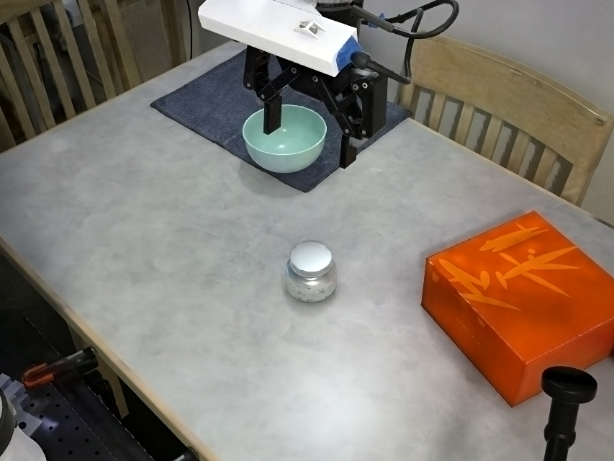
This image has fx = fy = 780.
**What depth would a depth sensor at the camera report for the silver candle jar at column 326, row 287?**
117.2 centimetres

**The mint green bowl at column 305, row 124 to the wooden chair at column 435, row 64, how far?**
28.1 centimetres

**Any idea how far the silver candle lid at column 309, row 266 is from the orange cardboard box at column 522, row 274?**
30.3 centimetres

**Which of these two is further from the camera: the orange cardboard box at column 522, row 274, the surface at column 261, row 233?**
the surface at column 261, row 233

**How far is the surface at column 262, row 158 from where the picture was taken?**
135.5 centimetres

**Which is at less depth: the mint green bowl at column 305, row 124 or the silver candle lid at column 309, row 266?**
the silver candle lid

